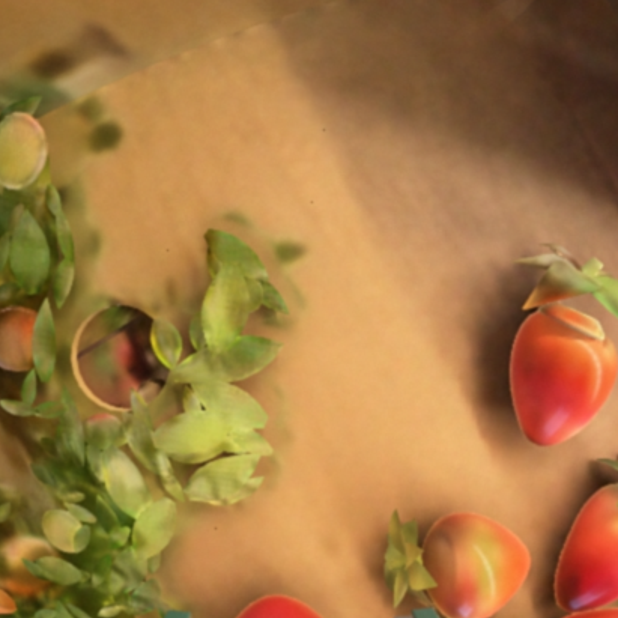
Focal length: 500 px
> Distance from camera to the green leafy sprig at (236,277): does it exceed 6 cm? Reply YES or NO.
YES
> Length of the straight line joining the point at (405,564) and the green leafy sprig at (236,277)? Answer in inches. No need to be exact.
3 in
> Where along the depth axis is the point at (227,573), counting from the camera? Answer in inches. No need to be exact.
4 in
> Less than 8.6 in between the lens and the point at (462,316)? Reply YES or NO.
YES
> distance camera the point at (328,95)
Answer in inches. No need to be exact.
4 in
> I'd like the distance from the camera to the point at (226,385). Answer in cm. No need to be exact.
9 cm
